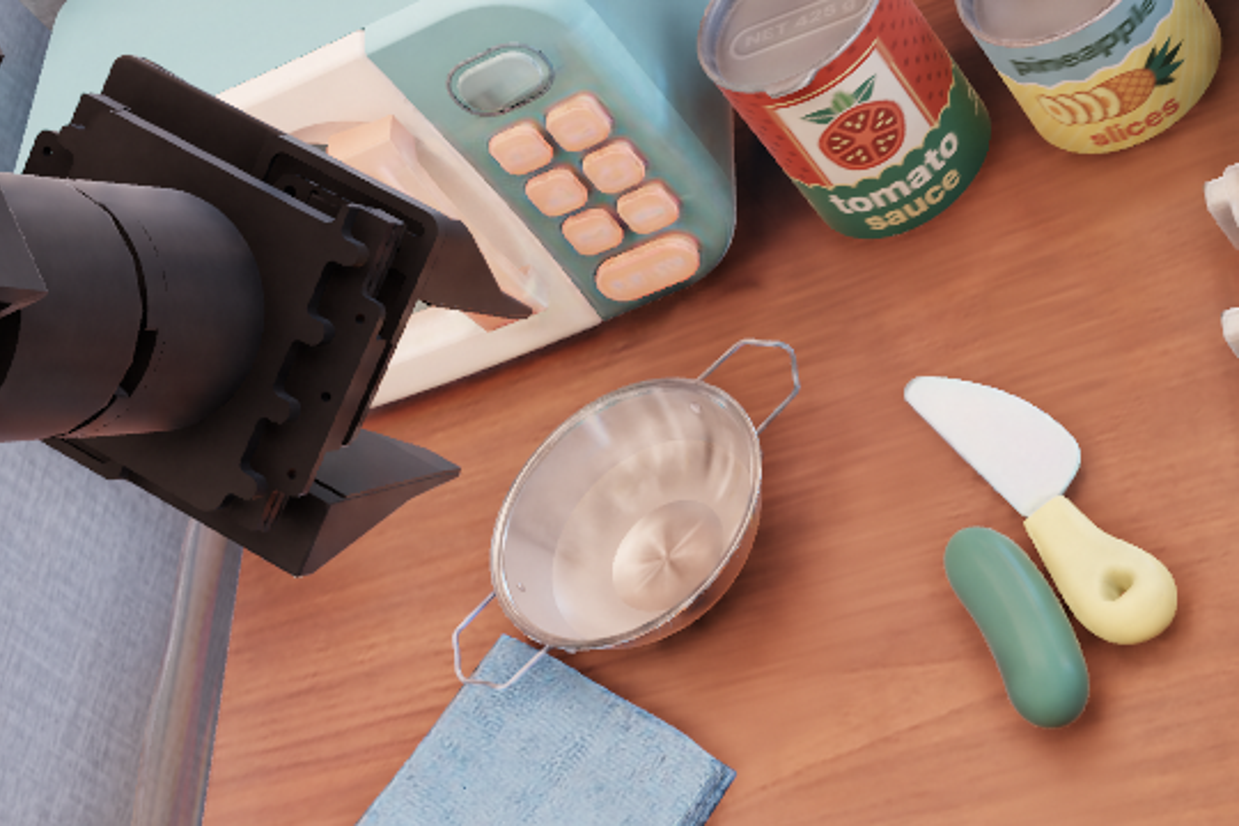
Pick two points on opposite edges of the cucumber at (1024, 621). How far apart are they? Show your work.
True size: about 2.3 cm
Endpoints: (986, 642), (1059, 604)
Apparent size = sqrt((1059 - 986)^2 + (642 - 604)^2) = 82 px
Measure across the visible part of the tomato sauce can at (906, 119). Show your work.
True size: about 6.4 cm
Endpoints: (803, 193), (965, 78)
Apparent size = sqrt((965 - 803)^2 + (193 - 78)^2) = 199 px
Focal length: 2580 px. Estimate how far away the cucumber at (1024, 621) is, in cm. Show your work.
Distance from the camera = focal length * true size / apparent size = 2580 * 2.3 / 82 = 72.4 cm
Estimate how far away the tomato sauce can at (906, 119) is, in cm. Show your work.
Distance from the camera = focal length * true size / apparent size = 2580 * 6.4 / 199 = 83.0 cm
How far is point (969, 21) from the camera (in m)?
0.796
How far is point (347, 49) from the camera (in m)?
0.804
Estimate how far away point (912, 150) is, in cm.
81.8
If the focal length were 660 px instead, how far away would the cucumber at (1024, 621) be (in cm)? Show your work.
Distance from the camera = focal length * true size / apparent size = 660 * 2.3 / 82 = 18.5 cm
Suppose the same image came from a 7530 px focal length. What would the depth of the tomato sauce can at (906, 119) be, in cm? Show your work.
Distance from the camera = focal length * true size / apparent size = 7530 * 6.4 / 199 = 242.2 cm
